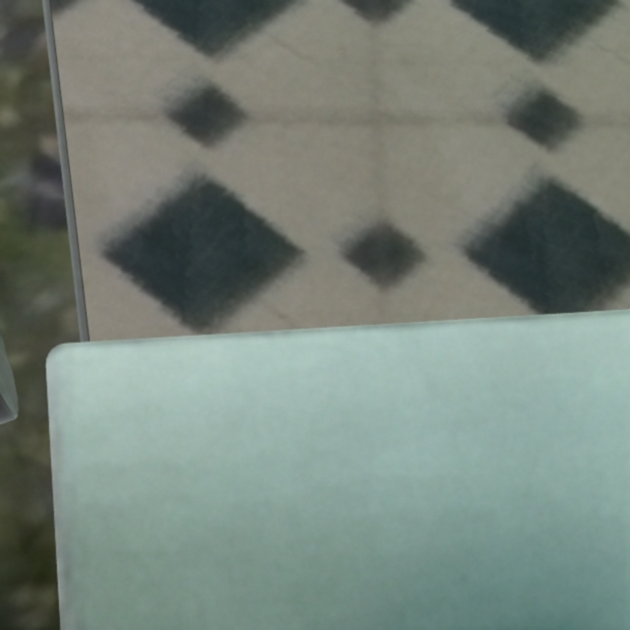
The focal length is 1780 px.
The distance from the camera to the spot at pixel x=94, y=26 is 1.67 m.
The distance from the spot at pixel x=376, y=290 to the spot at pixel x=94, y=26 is 0.39 m.
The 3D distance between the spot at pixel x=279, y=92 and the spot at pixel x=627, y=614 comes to 0.80 m.
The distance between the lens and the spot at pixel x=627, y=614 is 0.95 m.
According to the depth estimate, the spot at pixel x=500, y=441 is 1.01 m from the camera.
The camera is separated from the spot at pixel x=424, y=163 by 1.61 m.
